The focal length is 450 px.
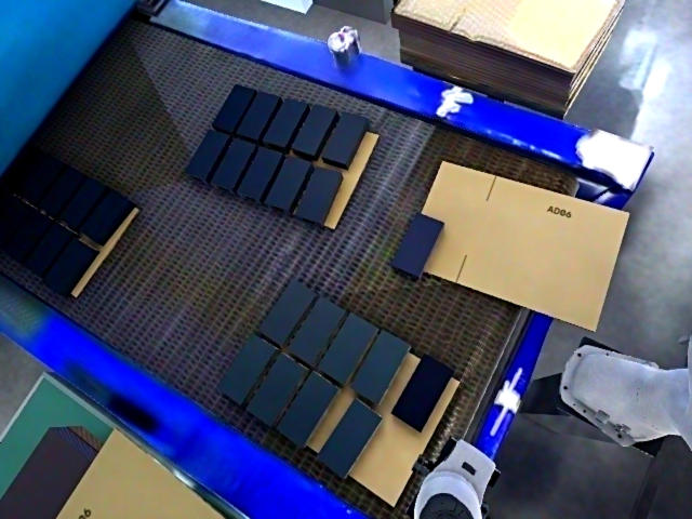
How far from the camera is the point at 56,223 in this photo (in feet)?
4.354

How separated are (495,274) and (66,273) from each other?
45.99 inches

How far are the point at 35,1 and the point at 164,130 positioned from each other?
1.453ft

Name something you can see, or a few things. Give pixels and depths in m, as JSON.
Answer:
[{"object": "dark blue box", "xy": [308, 347], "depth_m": 1.077}]

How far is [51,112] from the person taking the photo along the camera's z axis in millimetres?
1368

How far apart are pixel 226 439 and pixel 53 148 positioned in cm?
112.4

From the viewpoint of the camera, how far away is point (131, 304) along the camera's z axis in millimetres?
1246

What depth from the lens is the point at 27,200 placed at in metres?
1.419

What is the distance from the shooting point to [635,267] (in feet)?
5.984

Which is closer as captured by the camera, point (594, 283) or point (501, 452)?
point (594, 283)

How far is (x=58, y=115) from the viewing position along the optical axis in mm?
1521

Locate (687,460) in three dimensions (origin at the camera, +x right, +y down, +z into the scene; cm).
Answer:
(121.4, 71.4, 159.2)

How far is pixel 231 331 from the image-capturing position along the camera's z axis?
1.169 meters

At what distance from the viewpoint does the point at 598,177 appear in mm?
1116

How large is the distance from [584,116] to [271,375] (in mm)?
1874

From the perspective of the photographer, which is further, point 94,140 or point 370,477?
point 94,140

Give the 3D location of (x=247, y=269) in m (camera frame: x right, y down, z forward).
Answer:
(-0.269, 0.028, 1.216)
